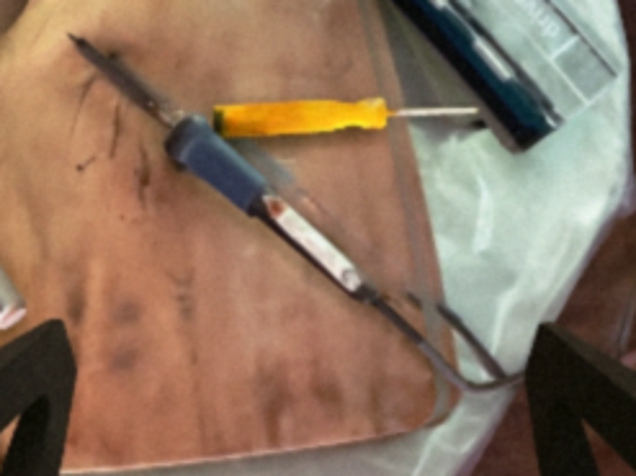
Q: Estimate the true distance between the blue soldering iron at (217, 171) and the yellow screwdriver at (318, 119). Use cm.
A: Going straight from the blue soldering iron at (217, 171) to the yellow screwdriver at (318, 119) covers 6.7 cm.
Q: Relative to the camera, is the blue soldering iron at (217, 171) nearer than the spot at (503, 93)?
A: yes
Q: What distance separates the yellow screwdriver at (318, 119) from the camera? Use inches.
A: The yellow screwdriver at (318, 119) lies at roughly 13.6 in from the camera.
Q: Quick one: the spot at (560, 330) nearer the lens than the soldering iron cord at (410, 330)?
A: yes
